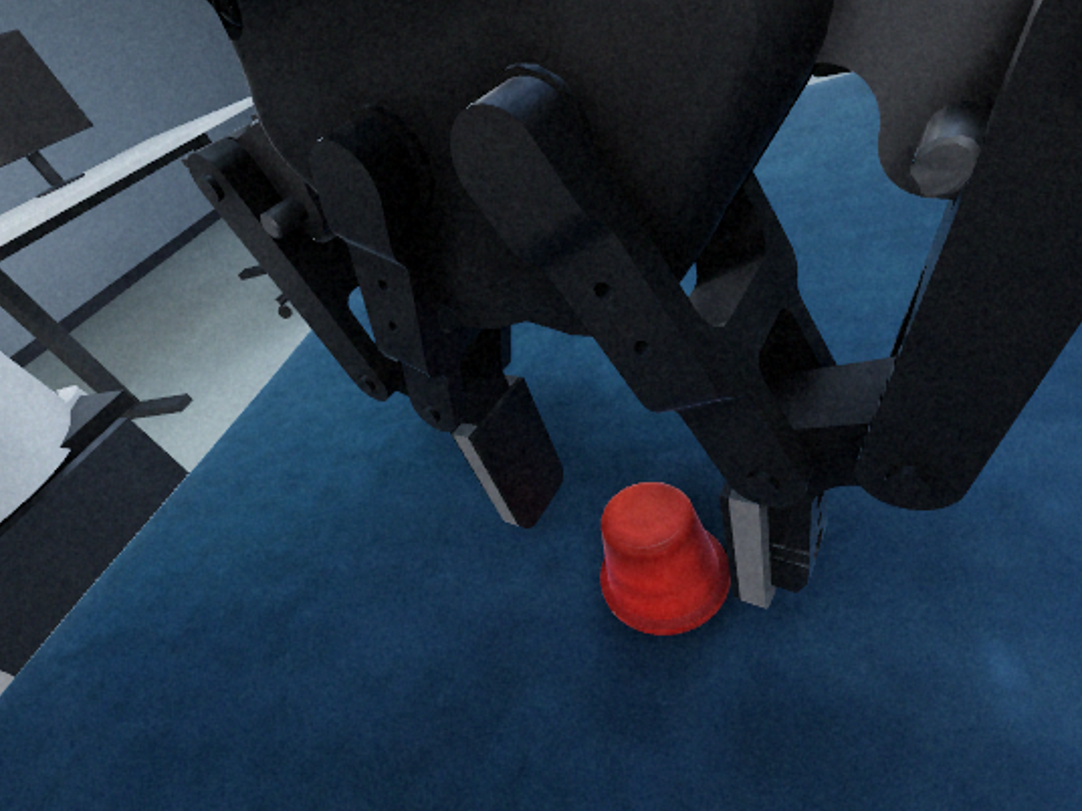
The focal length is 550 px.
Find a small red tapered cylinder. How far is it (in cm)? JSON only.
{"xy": [673, 551], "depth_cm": 12.2}
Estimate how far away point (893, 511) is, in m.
0.140
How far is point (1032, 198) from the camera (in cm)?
4.4
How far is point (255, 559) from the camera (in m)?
0.205
